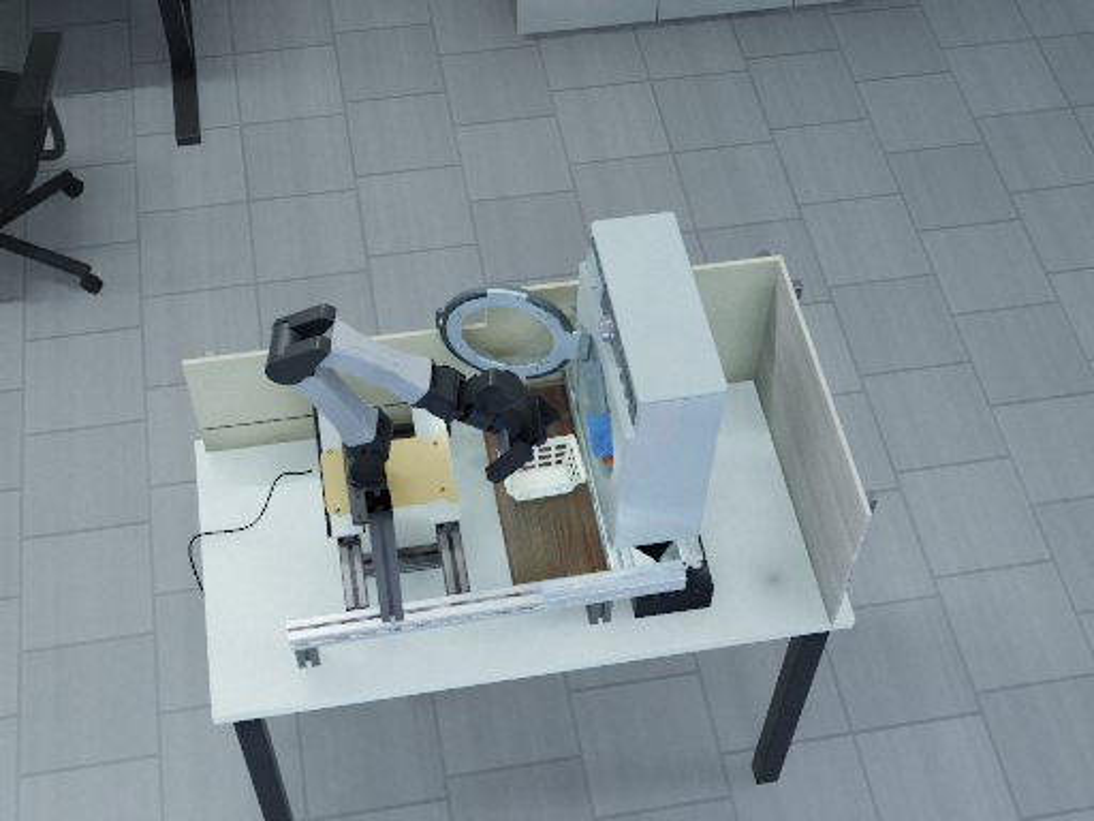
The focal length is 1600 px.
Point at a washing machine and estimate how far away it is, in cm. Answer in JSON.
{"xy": [665, 345], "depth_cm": 251.3}
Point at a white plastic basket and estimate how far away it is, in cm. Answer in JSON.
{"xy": [548, 482], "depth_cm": 292.9}
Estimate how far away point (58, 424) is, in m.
4.034
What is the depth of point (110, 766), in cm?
350.8
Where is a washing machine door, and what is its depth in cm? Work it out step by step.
Location: (520, 330)
Edge pixels: (436, 316), (579, 345)
Span in pixels = sqrt((579 - 436)^2 + (345 - 316)^2) = 146 px
Real span: about 25.8 cm
Depth = focal length * real span / span in pixels = 1600 * 25.8 / 146 = 282.7 cm
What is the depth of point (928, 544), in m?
3.885
